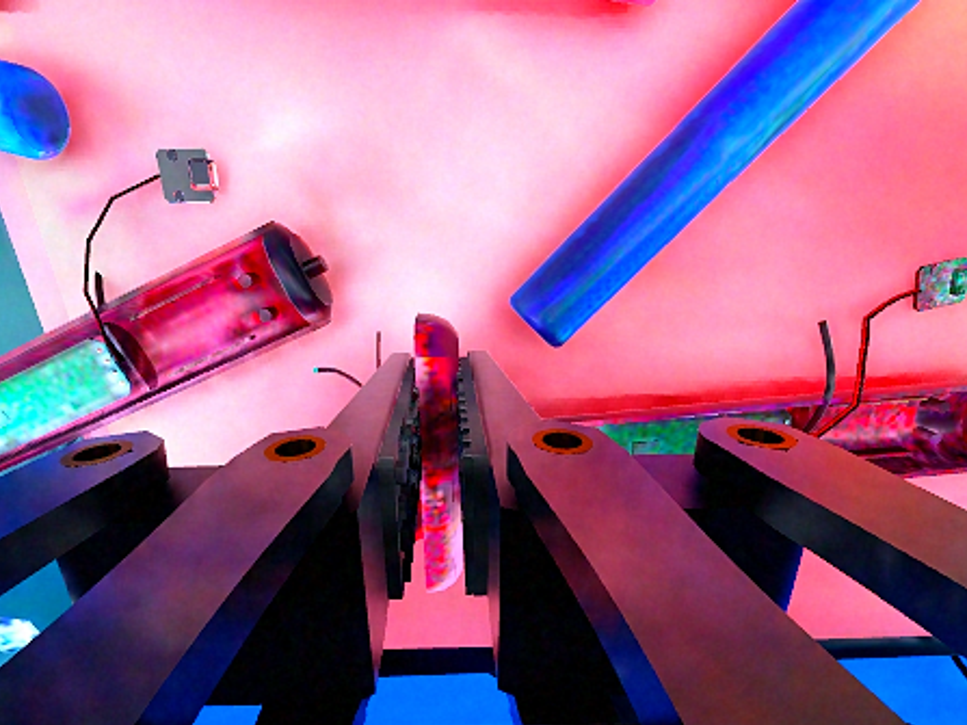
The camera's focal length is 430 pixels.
Under 300 mm from my fingertips to the small circuit board at (950,273)? True or false?
True.

What is the remaining forward travel for the fingers to reach the blue battery at (836,37)? Tell me briefly.
The approach depth from the fingertips to the blue battery at (836,37) is about 39 mm.

Relative to the gripper, is the blue battery at (836,37) on the left? True or false?
False.

